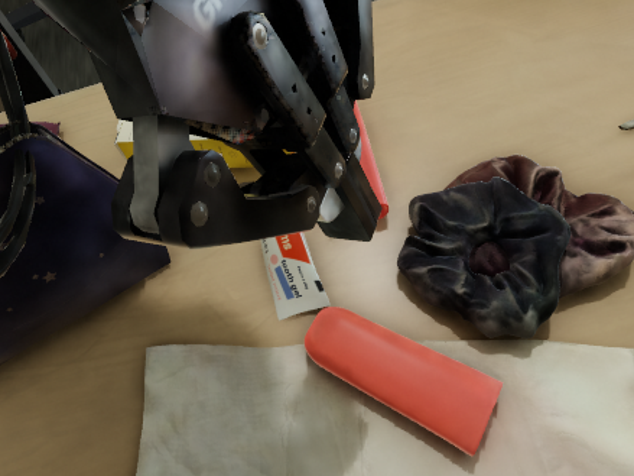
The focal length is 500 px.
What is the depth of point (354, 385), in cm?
27.9
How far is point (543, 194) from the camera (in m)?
0.310
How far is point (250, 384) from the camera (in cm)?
29.8
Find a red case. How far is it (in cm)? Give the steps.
Location: (428, 395)
Opposite edges: (307, 329), (488, 420)
Size in the image = sqrt((488 - 307)**2 + (420 - 329)**2) = 203 px
Physical size ~ 10.5 cm
Distance from the camera = focal length * physical size / size in the image = 500 * 10.5 / 203 = 25.9 cm
